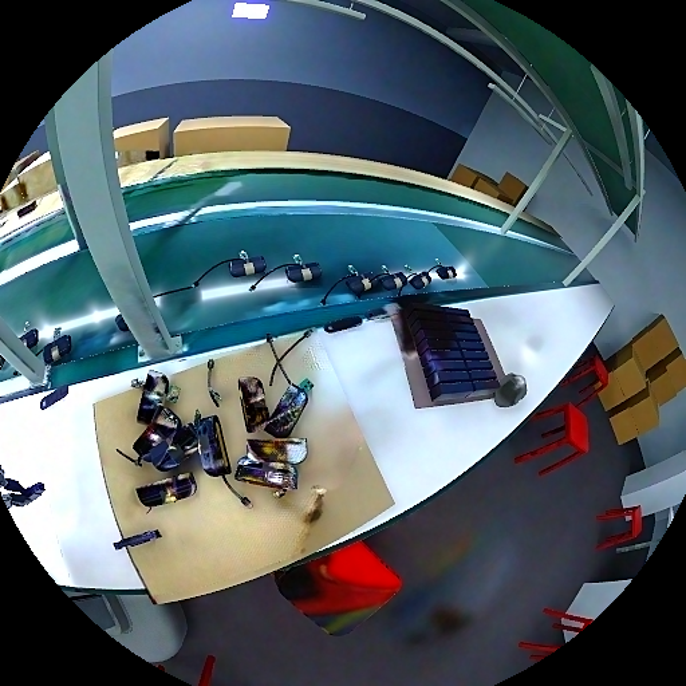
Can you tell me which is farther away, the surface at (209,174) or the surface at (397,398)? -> The surface at (209,174) is the farther one.
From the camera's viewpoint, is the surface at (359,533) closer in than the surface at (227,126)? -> yes
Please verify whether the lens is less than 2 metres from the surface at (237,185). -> yes
